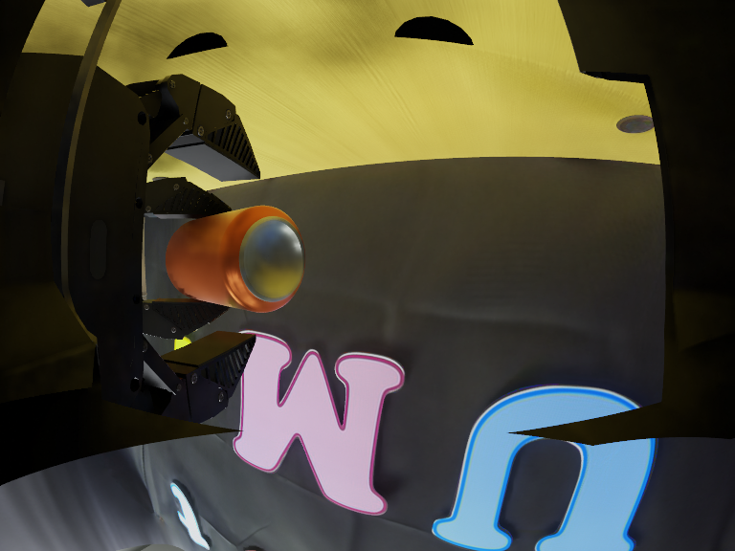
For my depth test, please say which of the orange pop can at pixel x=271, y=246 and the surface at x=434, y=109 is the farther object. surface at x=434, y=109
Distance, the surface at x=247, y=231 to the orange pop can at pixel x=271, y=246, in cm? Leave out the unit. 2.6
How far away from the viewer does the surface at x=390, y=101 sit, in cm? Leave out the unit. 34.3
What is the distance between the camera and the surface at x=189, y=409, in cm? Leave out the unit. 11.2
By what amount is the surface at x=324, y=44 deeper than the surface at x=247, y=231, in cm? Leave out the unit. 6.2
How far is the surface at x=62, y=270 from me, looking through this camera, in cm? Leave out the unit. 1.9
